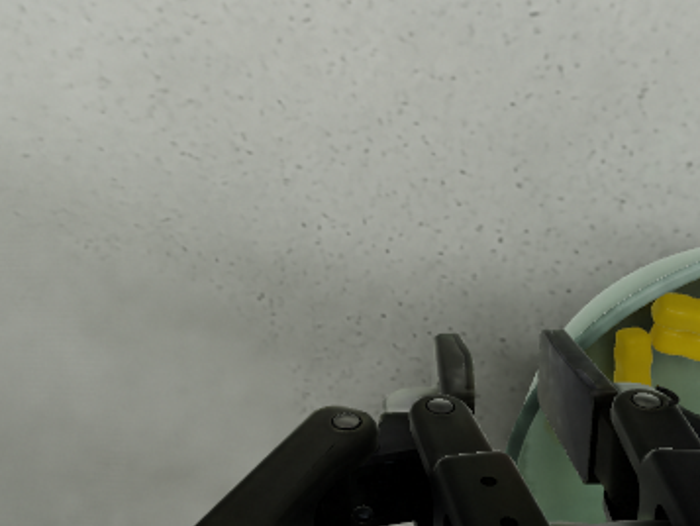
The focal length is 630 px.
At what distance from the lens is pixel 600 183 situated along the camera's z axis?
9.56 inches

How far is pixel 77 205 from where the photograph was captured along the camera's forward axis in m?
0.273

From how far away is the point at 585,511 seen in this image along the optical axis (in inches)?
9.82

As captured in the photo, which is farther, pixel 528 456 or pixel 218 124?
pixel 218 124

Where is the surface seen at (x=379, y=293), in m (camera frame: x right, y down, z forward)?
(0.013, 0.013, 0.269)

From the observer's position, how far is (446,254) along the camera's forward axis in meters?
0.260

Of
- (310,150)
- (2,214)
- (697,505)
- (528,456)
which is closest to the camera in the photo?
(697,505)

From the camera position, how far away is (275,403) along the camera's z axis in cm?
29.2

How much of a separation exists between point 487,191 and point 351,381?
10.4cm

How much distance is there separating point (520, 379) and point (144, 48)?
0.208 metres

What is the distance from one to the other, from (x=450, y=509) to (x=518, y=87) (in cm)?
18.2

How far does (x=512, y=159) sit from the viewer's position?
0.801 ft

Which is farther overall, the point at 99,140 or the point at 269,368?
the point at 269,368

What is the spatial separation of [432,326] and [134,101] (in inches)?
6.12

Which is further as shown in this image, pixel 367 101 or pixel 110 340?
pixel 110 340

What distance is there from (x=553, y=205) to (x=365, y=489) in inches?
6.55

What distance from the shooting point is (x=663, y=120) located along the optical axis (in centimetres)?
23.3

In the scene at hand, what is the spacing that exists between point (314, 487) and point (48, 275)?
0.228m

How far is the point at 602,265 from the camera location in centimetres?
25.3

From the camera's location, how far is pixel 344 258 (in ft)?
0.871

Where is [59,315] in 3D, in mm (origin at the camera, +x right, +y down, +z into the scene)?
(-134, 24, 291)

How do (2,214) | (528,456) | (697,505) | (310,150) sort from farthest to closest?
(2,214) > (310,150) > (528,456) > (697,505)

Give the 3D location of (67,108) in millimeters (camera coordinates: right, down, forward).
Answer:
(-117, -64, 259)
